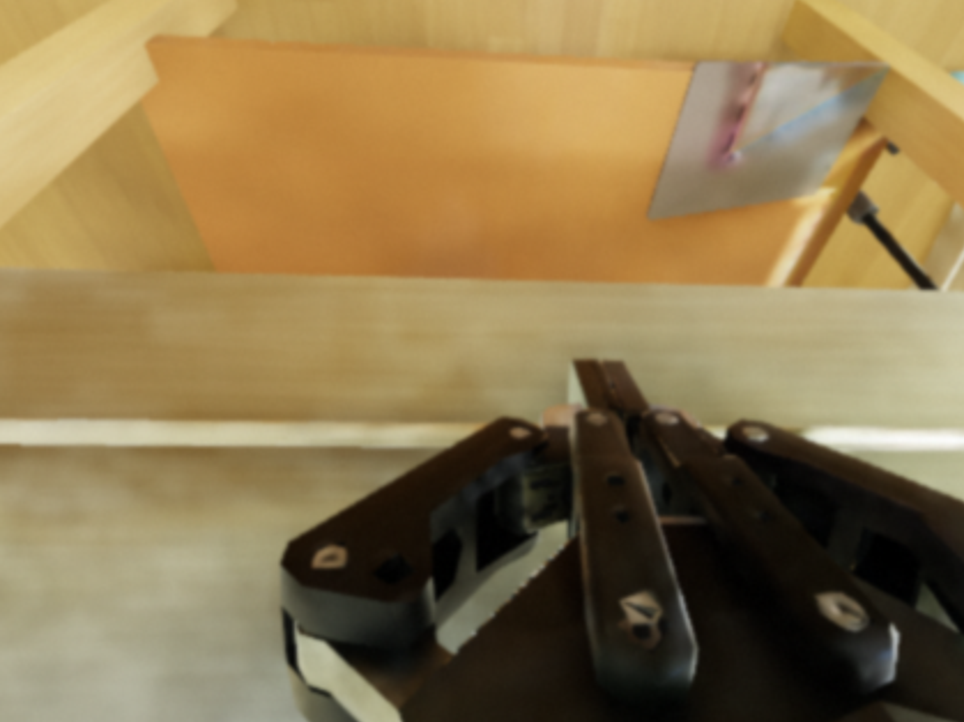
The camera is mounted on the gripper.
horizontal and vertical end effector correction for point (109, 318): 196mm left, 5mm up
fingertip-to-point (152, 373) lateral offset: 165mm left
point (129, 355) left-right relation to gripper: left
forward reach from the gripper tips to point (152, 373): 42mm
gripper advance to level with point (129, 355): 49mm
